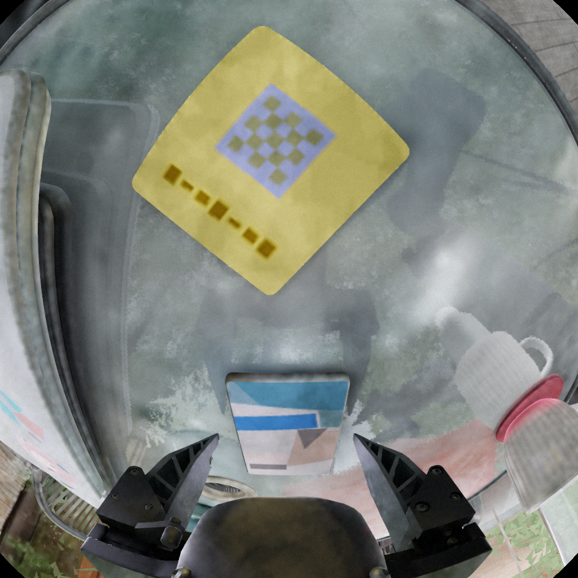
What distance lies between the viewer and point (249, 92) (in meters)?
0.079

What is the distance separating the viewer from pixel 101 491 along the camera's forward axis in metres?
0.155

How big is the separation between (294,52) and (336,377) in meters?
0.143

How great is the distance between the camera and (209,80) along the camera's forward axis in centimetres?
7.6

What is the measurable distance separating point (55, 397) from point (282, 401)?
123 millimetres

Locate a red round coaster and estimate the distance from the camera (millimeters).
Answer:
[536, 394], 152 millimeters

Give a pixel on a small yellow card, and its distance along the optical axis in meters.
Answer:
(258, 167), 0.091 meters

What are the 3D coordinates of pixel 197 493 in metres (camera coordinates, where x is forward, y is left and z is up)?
(0.101, 0.045, -0.101)

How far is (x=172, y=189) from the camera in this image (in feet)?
0.308

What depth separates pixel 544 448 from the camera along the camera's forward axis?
0.370 ft

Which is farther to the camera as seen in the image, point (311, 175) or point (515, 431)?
point (515, 431)

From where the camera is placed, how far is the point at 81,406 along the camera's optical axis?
12.6cm

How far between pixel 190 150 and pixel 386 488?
0.528 feet

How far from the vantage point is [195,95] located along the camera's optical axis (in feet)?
0.256

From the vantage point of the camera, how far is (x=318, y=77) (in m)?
0.076

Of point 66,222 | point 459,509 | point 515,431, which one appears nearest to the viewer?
point 459,509

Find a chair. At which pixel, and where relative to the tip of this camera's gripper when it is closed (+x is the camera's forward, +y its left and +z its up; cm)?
(94, 519), offset (29.9, 58.7, -60.7)

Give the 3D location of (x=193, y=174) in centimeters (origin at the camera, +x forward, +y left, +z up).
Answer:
(9.1, 3.6, 4.3)

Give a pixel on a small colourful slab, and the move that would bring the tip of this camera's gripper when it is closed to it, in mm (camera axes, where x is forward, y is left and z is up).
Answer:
(265, 406), offset (-10, 11, 27)

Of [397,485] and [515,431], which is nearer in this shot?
[397,485]
